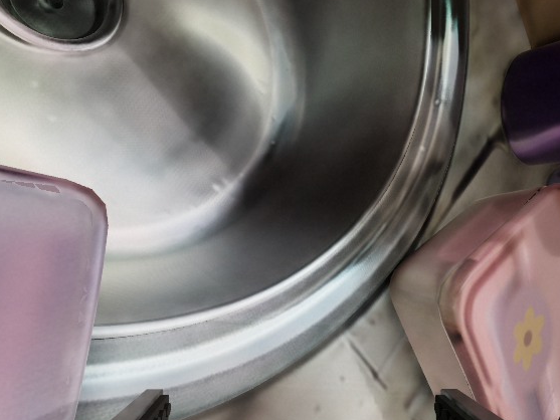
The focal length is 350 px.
Query: Ranking pixel (133,195) and pixel (414,326) by distance from the camera, which comes out farther?
[1] pixel (133,195)
[2] pixel (414,326)
Result: [1] pixel (133,195)
Query: Tell me which of pixel (191,152) and pixel (77,269) sits nearer to the lens.
[1] pixel (191,152)
[2] pixel (77,269)
Result: [2] pixel (77,269)
Query: Which would the camera see as farther away: pixel (383,226) or pixel (288,325)?
[1] pixel (383,226)
[2] pixel (288,325)
Result: [1] pixel (383,226)
Query: Estimate depth: pixel (115,187).
[1] 40.4 centimetres
[2] 59.3 centimetres
[3] 27.6 centimetres
Result: [3] 27.6 centimetres
Query: need distance pixel (133,195) to pixel (288,325)
[1] 8.9 centimetres
[2] 25.0 centimetres
[3] 12.5 centimetres
[4] 17.7 centimetres
Result: [4] 17.7 centimetres
